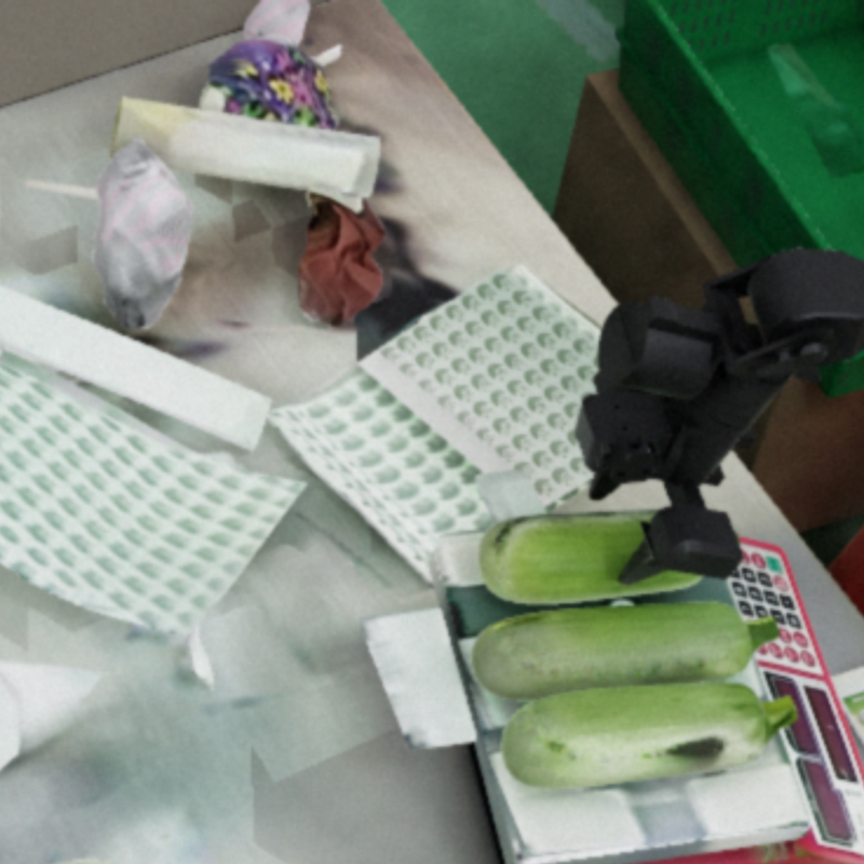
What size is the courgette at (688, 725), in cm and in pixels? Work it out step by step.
True span ~ 21.7 cm
Opposite edges: (502, 749), (795, 712)
Span in the image = sqrt((795 - 502)**2 + (749 - 712)**2) = 295 px
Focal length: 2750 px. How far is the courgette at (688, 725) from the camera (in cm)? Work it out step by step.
Distance from the camera = focal length * true span / span in the image = 2750 * 21.7 / 295 = 202.3 cm
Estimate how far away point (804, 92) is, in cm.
327.9
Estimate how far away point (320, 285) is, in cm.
231.8
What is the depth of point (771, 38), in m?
3.306
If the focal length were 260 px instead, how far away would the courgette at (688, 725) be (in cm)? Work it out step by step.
Distance from the camera = focal length * true span / span in the image = 260 * 21.7 / 295 = 19.1 cm
